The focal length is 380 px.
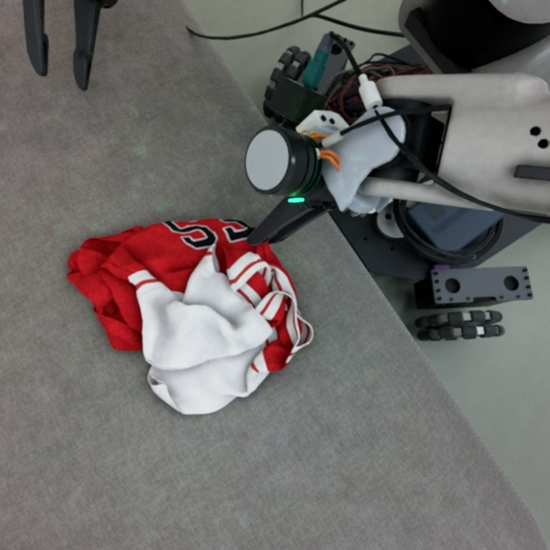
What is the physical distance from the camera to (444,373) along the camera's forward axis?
2.541 feet

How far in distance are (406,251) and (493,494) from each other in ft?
1.313

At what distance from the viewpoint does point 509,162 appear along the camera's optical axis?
0.210 metres

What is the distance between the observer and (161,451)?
1.146 feet

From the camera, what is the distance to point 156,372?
1.165 feet

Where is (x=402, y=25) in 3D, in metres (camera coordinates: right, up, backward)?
(0.136, 0.267, -0.404)

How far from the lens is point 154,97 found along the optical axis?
441mm

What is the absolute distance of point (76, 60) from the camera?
36.2 cm

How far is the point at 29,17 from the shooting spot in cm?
30.5

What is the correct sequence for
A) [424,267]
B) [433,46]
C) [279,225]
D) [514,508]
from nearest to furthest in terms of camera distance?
[279,225] → [433,46] → [514,508] → [424,267]

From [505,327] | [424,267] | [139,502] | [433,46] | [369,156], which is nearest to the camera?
[369,156]

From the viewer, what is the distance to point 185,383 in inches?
14.06

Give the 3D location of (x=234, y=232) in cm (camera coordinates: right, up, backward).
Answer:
(-3.8, 4.0, -36.0)

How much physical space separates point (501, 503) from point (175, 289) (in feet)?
1.306

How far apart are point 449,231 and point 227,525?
0.534 m

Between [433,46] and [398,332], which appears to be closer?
[433,46]

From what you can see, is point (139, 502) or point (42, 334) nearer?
point (139, 502)

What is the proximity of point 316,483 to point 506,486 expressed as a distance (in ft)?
0.736

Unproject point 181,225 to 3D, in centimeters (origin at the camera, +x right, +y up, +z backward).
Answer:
(-9.3, 4.9, -37.5)

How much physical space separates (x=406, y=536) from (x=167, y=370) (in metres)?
0.269

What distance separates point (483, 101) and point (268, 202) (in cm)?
24.9

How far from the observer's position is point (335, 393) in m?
0.376

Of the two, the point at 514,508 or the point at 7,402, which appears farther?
the point at 514,508
